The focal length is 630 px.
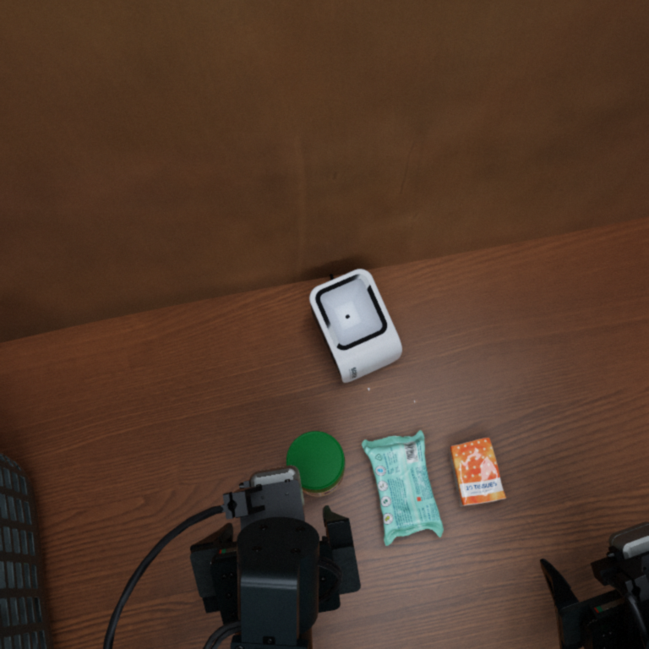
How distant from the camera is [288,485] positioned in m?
0.519

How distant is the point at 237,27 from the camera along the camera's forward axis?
1.623 ft

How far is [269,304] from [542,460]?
41.2 cm

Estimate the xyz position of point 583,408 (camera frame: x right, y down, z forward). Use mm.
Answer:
(332, 108, 809)

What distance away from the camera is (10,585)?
733mm

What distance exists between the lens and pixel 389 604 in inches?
28.91

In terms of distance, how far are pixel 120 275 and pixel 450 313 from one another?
43.7 cm

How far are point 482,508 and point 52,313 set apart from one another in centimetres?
60.4

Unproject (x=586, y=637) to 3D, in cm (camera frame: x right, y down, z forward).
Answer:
(22.9, 27.4, 55.2)

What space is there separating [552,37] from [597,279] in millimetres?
406

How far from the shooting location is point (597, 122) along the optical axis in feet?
2.241

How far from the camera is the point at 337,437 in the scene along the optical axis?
2.648 feet

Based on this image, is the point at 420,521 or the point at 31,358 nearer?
the point at 420,521

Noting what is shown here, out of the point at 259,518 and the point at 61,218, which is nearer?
the point at 259,518

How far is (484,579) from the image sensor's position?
740mm

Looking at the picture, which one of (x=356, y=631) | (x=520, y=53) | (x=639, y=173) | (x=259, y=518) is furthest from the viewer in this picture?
(x=639, y=173)

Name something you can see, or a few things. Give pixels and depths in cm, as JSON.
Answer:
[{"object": "white barcode scanner", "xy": [344, 329], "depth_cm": 78.4}]

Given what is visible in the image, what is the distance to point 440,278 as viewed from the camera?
0.882 meters
